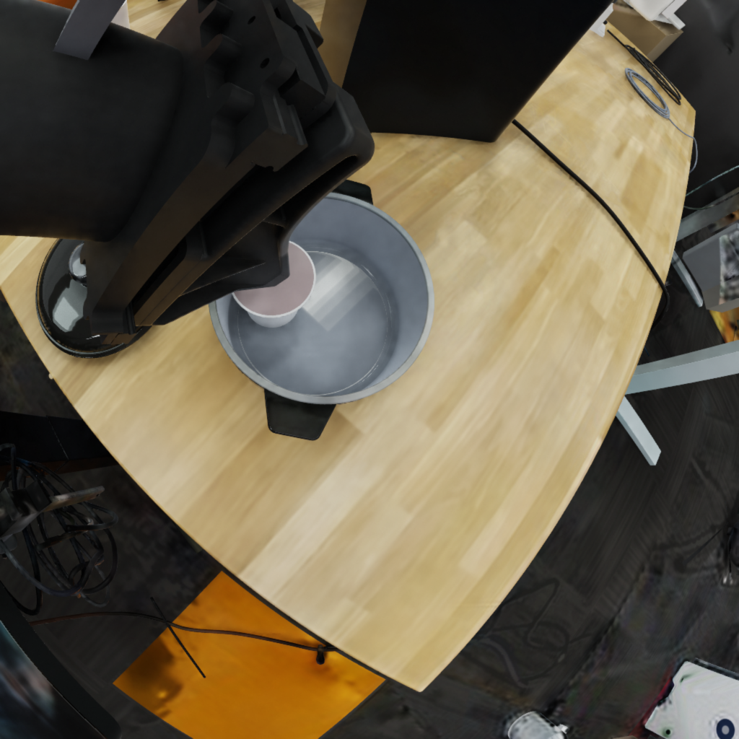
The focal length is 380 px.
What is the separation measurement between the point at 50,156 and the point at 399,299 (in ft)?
0.74

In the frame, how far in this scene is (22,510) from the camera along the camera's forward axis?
0.553 feet

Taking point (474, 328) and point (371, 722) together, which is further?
point (371, 722)

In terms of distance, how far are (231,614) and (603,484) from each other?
4.320 ft

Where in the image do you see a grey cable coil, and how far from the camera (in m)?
(636, 89), 0.500 m

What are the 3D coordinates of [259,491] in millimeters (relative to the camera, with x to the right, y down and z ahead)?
(-71, 79, 227)

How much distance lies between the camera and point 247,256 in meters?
0.14

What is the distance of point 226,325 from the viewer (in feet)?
0.72

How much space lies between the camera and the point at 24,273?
0.20 m

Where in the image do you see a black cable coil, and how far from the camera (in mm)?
(650, 66), 610 mm

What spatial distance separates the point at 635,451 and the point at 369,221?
154.7cm

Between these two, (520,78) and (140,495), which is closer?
(520,78)

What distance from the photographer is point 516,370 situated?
0.946 feet

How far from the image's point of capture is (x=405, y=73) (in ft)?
0.74

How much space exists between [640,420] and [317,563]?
1.49 meters

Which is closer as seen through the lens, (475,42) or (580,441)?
(475,42)

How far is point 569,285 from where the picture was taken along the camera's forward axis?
32.2cm

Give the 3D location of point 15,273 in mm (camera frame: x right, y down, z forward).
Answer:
(-285, -78, 201)

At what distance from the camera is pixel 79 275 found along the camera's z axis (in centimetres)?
18.7
